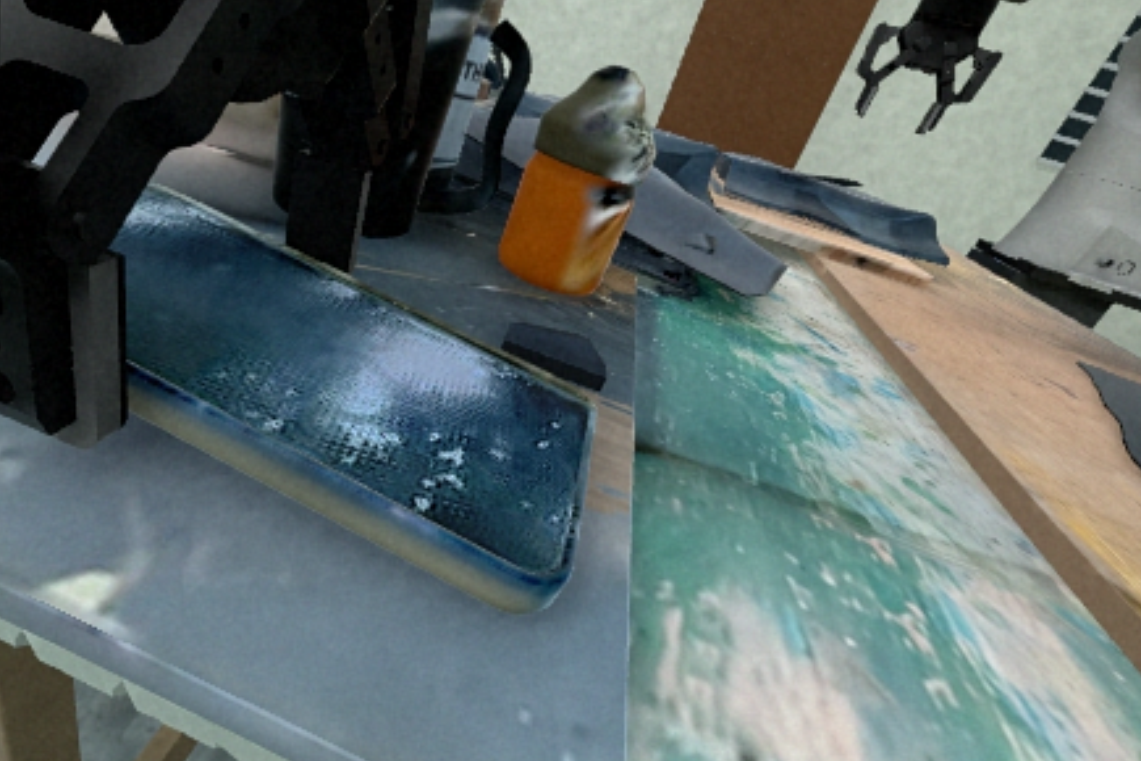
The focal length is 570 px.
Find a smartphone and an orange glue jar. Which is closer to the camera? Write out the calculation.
Smartphone: at (260, 373), depth ≈ 12.3 cm
Orange glue jar: at (560, 250), depth ≈ 26.2 cm
Comparison: 12.3 < 26.2
Answer: smartphone
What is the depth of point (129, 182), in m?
0.086
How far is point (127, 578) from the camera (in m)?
0.095
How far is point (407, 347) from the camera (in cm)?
15.5
